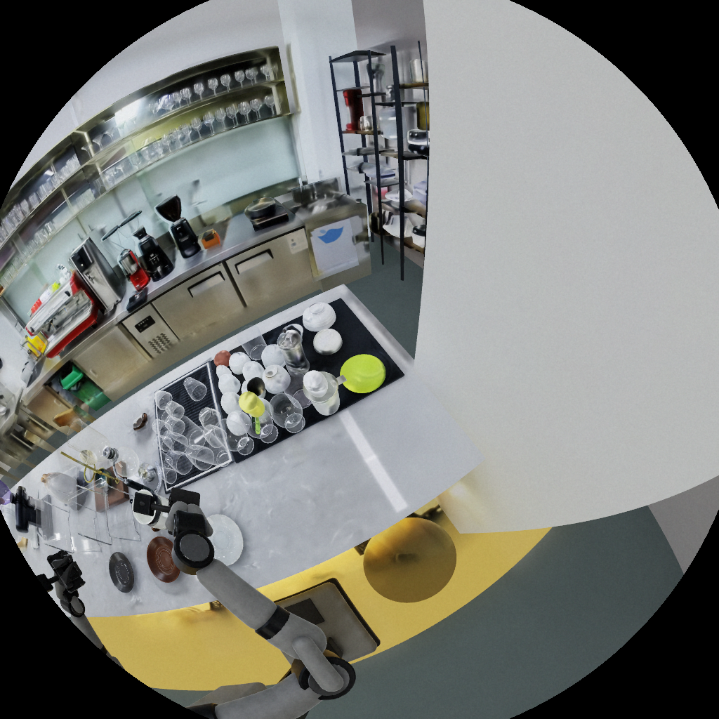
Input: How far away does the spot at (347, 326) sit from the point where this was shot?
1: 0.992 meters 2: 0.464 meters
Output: 1
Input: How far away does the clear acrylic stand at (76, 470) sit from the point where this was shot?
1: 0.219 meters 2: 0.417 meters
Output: 2
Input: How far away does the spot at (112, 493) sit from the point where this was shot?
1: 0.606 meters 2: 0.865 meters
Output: 1
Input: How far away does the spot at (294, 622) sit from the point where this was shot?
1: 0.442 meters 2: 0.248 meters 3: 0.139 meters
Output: 2
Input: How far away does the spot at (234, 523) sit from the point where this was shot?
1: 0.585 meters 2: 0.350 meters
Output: 1
